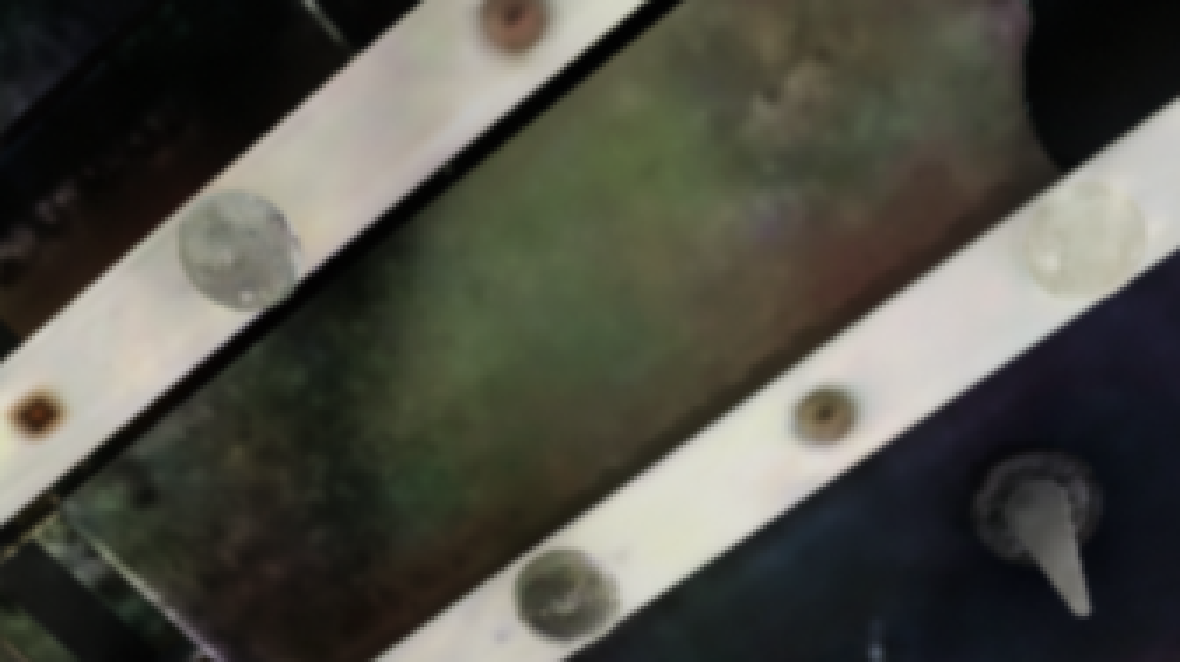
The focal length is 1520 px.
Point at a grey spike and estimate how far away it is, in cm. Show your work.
Position in the image: (1031, 499)
Edge pixels: (974, 518), (1092, 534)
Size in the image = sqrt((1092 - 974)**2 + (534 - 518)**2) = 119 px
Physical size ~ 1.7 cm
Depth = focal length * physical size / size in the image = 1520 * 1.7 / 119 = 21.7 cm
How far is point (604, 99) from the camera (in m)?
0.192
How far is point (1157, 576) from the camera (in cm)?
22.3
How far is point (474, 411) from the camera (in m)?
0.211
